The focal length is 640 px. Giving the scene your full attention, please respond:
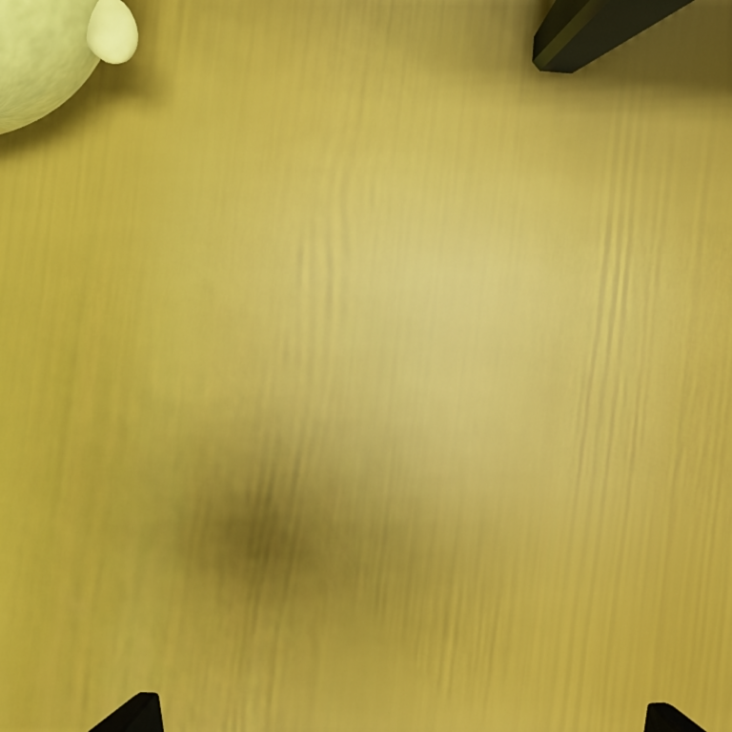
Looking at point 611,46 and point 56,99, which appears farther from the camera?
point 611,46

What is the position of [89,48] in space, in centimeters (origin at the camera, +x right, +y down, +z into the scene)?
(-10.7, -12.3, 24.8)

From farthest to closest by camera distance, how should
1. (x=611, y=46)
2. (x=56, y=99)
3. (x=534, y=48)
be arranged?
(x=534, y=48) > (x=611, y=46) > (x=56, y=99)

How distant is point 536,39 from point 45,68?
21.3 centimetres

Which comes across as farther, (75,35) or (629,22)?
(629,22)

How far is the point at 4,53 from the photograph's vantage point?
0.745 feet

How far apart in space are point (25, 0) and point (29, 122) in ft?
0.193

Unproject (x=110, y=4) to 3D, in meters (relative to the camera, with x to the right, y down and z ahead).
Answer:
(-0.096, -0.135, 0.240)

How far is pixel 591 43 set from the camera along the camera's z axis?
0.280m

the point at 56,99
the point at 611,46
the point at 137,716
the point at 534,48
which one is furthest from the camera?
the point at 534,48

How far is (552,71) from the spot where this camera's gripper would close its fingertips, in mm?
296

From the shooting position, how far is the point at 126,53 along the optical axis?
24.5cm

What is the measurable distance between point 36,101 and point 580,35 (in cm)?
22.6

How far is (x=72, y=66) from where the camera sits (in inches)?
9.75

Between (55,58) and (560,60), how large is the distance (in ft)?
0.702

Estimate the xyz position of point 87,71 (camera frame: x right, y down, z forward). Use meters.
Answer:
(-0.112, -0.119, 0.259)

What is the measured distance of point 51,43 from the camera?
0.765ft

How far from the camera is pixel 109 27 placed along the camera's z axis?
23.9 cm

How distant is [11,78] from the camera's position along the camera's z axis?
23.5cm

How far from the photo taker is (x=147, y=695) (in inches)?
3.76

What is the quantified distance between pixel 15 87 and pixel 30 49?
0.017 metres

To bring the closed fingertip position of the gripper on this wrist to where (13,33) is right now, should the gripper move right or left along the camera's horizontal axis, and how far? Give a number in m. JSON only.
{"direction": "left", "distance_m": 0.128}

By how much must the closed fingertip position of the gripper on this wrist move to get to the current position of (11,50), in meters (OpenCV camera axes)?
(-0.130, -0.167, 0.129)

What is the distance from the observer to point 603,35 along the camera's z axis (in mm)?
274
